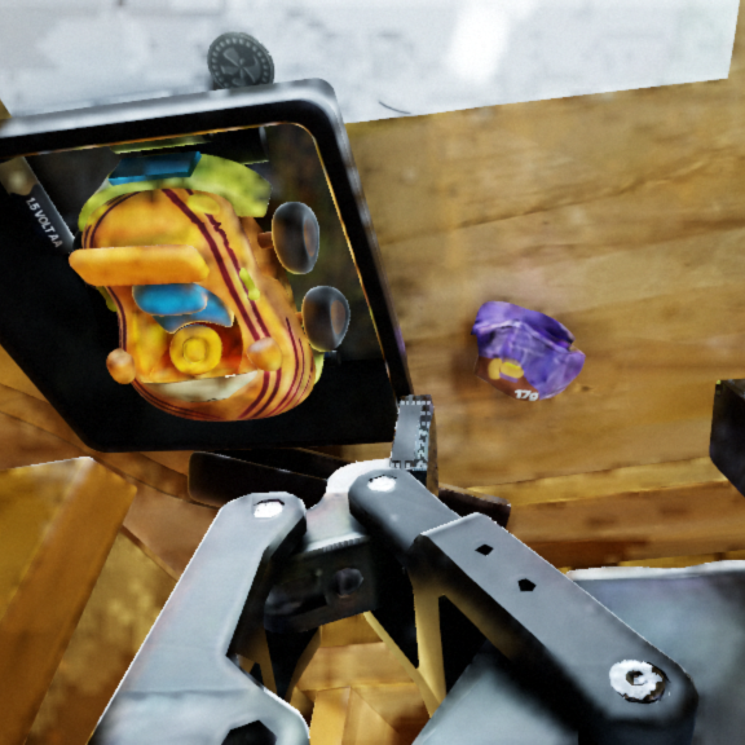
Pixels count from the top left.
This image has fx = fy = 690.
The coin at (x=241, y=58) width? 2.4 cm
The orange toy car at (x=159, y=232) width? 8.4 cm
Please compute the straight-line distance between the orange toy car at (x=159, y=232) and the coin at (x=241, y=58). 7.3 cm
